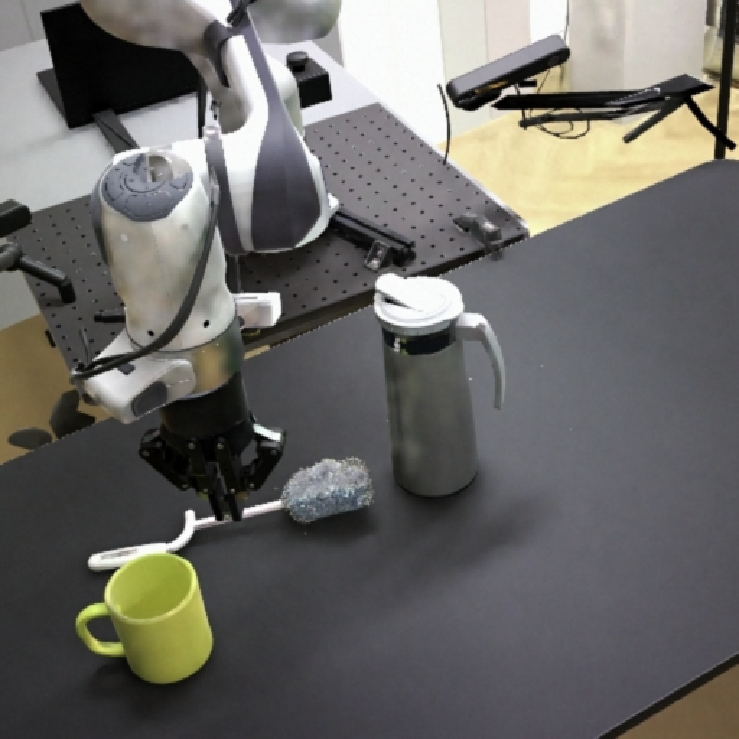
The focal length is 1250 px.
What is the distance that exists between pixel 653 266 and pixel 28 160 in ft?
3.560

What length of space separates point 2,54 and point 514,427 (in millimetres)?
1558

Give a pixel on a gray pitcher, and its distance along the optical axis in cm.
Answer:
(442, 455), 131.3 cm

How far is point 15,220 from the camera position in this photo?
4.969 feet

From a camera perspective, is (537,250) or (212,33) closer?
(212,33)

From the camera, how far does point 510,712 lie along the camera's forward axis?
1.133 meters

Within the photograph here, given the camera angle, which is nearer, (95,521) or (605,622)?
(605,622)

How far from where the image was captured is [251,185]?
0.985 meters

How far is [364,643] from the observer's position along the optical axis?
121.3cm

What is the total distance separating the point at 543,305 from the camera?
160.6 centimetres

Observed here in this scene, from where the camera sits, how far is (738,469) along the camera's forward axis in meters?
1.339

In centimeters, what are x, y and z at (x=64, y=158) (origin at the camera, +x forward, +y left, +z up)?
(210.9, 51.6, 35.8)

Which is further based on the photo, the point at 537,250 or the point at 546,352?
the point at 537,250

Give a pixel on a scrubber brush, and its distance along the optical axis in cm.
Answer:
(339, 492), 130.8 cm

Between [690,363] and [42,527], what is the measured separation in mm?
775

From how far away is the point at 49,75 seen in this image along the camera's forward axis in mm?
2340

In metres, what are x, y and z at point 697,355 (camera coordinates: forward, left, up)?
(1.494, -0.393, 0.016)

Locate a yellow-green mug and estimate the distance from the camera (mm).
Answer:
(168, 615), 1144 mm

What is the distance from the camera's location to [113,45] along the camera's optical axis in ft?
6.900

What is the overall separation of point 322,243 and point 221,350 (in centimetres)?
81.9
